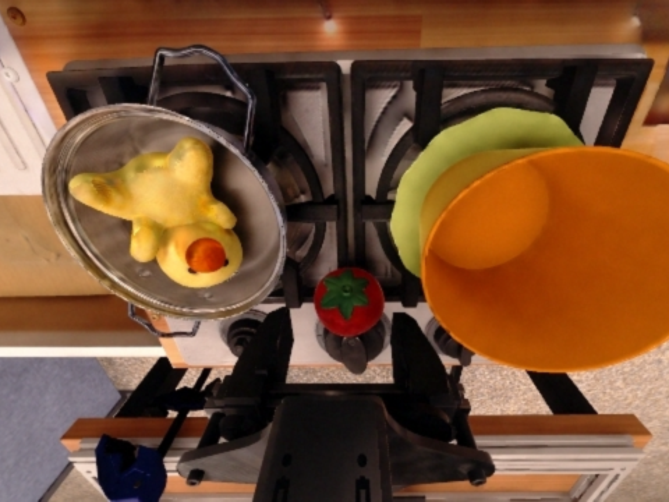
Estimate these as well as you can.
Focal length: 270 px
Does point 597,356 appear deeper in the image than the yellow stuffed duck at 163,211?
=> nope
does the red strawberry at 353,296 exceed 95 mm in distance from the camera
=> yep
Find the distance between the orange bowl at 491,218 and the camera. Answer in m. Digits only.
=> 0.130
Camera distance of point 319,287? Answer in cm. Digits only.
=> 15.6
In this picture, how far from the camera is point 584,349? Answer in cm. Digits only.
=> 9.6
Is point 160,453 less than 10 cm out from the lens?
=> nope
